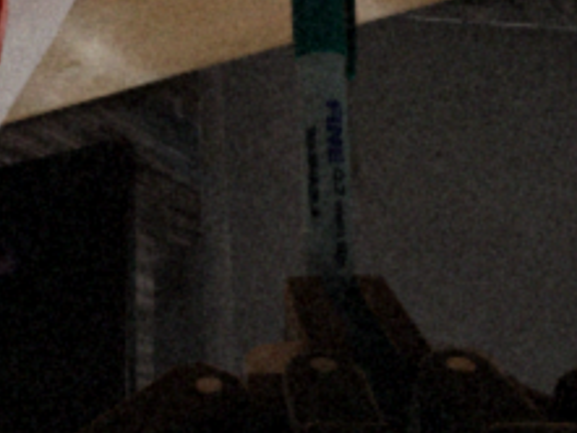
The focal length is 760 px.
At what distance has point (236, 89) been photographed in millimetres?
1497

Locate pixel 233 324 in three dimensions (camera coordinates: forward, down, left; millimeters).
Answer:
(1316, 180, 97)

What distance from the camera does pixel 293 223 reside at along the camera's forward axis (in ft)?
4.649

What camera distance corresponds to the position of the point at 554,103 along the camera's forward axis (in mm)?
1673

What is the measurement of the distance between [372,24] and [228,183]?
0.506 m

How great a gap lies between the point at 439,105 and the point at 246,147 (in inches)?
16.45

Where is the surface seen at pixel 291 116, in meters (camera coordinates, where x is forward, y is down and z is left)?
(1.505, -0.199, -0.002)

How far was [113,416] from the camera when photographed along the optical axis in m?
0.105

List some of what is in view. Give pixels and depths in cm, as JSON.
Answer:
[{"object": "green capped marker", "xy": [335, 225], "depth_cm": 16.6}]

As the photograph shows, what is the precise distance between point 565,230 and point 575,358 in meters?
0.240

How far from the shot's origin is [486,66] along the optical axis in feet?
5.480

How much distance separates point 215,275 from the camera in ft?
4.378

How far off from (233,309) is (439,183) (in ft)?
1.579

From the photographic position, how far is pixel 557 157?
5.309 ft

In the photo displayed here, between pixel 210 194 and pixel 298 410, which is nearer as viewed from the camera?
pixel 298 410

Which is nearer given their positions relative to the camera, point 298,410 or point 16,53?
point 298,410

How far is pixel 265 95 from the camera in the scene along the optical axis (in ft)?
4.950
